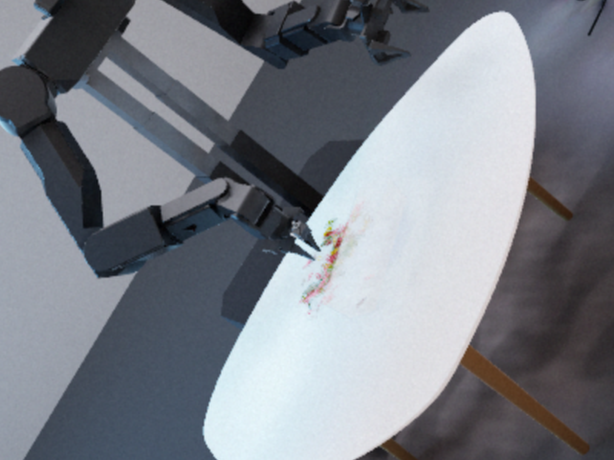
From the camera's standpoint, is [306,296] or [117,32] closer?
[306,296]

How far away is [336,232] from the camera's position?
6.154ft

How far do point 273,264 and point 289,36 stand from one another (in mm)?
726

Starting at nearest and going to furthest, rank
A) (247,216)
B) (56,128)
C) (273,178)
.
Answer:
(247,216)
(56,128)
(273,178)

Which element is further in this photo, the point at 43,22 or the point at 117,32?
the point at 117,32

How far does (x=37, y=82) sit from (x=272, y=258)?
0.87m

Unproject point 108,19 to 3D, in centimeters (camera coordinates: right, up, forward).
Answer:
(-41.3, 44.0, 193.3)

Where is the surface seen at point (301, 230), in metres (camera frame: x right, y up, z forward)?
(-0.010, -0.001, 1.709)

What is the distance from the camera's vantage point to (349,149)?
2.56m

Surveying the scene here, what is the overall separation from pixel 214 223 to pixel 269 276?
0.68 m

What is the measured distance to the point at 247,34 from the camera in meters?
2.12

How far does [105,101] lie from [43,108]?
0.27 metres

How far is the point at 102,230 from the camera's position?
1.80 metres

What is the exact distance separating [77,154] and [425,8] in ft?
2.48

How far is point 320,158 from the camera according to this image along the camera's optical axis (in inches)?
104.75

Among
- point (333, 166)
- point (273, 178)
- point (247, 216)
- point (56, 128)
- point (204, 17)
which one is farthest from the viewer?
point (333, 166)

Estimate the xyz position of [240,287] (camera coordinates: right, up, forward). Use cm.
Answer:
(-18.6, -16.1, 256.2)

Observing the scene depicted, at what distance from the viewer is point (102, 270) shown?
1806mm

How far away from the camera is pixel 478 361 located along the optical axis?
1.53 metres

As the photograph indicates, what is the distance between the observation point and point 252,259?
8.548 ft

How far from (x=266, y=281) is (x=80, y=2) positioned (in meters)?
0.90

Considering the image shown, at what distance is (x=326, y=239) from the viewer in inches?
74.37

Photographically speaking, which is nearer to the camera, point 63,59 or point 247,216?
point 247,216
